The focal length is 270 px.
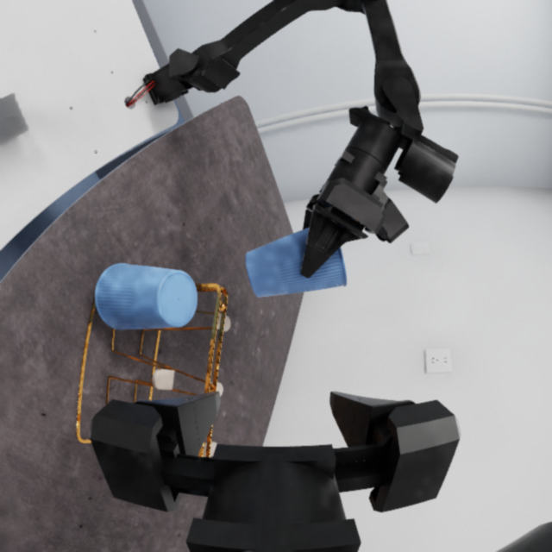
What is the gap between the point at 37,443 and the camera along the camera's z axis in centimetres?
18.8

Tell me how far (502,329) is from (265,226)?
0.909 metres

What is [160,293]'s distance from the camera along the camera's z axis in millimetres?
240

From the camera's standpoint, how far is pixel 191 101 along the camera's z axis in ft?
4.661

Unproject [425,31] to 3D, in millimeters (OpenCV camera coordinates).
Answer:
(752, -1229, 809)

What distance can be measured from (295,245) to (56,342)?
1.029ft

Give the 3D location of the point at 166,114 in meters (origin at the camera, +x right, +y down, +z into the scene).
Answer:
(-0.212, -0.312, 0.428)

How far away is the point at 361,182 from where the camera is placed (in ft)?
0.912

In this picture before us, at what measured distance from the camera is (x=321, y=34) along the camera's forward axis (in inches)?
38.86

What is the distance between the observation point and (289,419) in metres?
0.779

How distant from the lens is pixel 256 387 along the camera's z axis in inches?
28.26

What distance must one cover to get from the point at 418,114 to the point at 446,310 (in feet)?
2.769

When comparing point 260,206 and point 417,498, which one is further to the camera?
point 260,206

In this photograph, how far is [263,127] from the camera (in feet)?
4.732

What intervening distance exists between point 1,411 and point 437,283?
125.2cm

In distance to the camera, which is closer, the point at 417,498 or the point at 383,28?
the point at 417,498

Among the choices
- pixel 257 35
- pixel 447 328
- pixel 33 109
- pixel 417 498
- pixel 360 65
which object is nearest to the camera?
pixel 417 498
